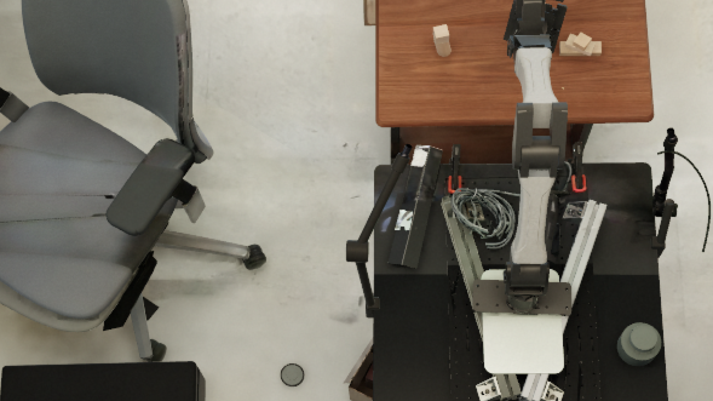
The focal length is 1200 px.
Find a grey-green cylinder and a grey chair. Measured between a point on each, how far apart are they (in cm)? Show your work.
Grey-green cylinder: pixel (633, 341), depth ≈ 242.2 cm
Grey chair: pixel (124, 32), depth ≈ 266.2 cm
Gap across the image ≈ 125.3 cm
Depth gap = 266.2 - 242.2 = 24.0 cm
Total distance = sqrt(gap across the image^2 + depth gap^2) = sqrt(125.3^2 + 24.0^2) = 127.6 cm
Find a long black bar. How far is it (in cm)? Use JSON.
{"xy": [409, 246], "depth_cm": 258.9}
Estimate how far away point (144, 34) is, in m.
2.612
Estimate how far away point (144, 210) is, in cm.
258.3
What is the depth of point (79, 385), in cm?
313.9
